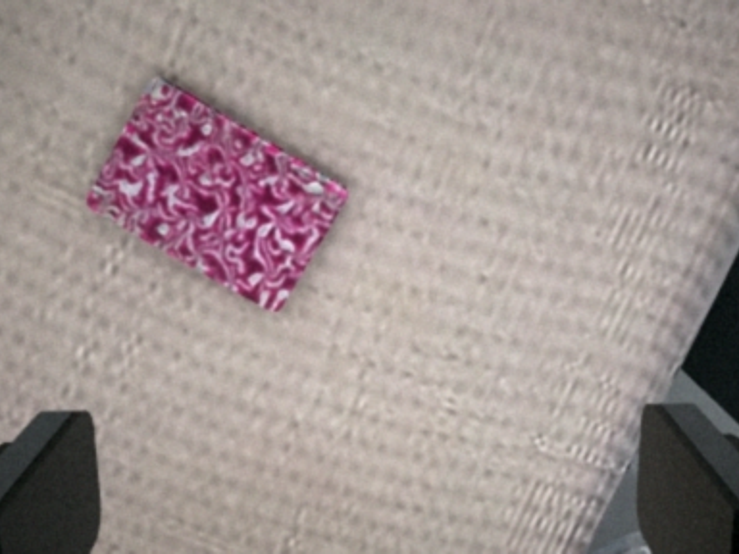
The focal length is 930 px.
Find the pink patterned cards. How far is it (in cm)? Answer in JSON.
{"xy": [203, 210], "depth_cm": 36.6}
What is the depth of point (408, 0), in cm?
35.5
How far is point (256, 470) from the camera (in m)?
0.398
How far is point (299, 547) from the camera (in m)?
0.406
